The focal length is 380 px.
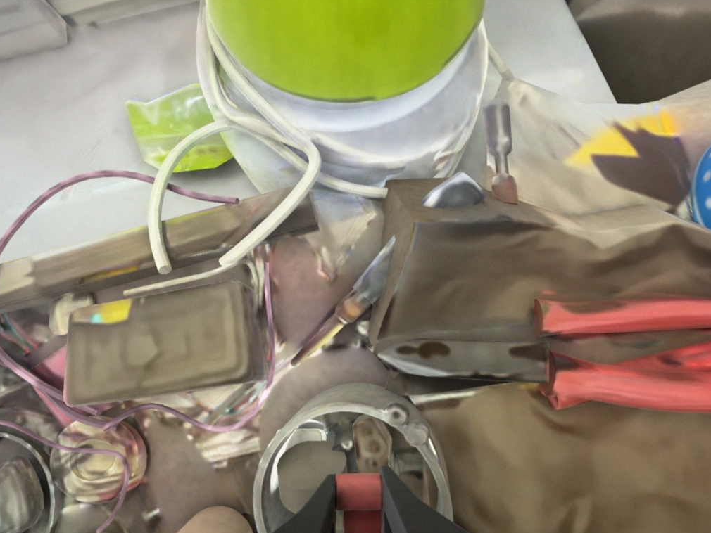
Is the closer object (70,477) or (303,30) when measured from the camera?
(303,30)

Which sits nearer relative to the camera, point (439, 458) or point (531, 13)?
point (439, 458)

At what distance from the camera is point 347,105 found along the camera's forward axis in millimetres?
199

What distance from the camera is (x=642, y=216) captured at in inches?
7.25

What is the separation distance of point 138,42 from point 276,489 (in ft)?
1.314

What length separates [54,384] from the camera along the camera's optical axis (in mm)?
201

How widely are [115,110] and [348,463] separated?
0.355 metres

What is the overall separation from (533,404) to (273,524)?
12.8cm

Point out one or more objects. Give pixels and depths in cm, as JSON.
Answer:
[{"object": "red handled pliers", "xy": [426, 354], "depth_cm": 17.7}, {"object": "white cable coil", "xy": [246, 89], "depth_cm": 19.0}, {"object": "pinkish purple wire", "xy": [26, 212], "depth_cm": 19.8}]

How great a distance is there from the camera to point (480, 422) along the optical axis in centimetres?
17.5

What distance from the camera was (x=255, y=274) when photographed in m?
0.190

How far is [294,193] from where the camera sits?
0.177 m

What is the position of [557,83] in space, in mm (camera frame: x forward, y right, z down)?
(338, 179, -163)

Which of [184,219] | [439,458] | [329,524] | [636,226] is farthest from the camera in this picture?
[184,219]

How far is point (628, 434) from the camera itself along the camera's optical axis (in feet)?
0.562

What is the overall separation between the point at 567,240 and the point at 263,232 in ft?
0.467

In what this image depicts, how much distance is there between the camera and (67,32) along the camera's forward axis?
361mm

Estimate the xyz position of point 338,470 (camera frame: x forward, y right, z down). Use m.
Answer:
(0.162, -0.007, 0.088)
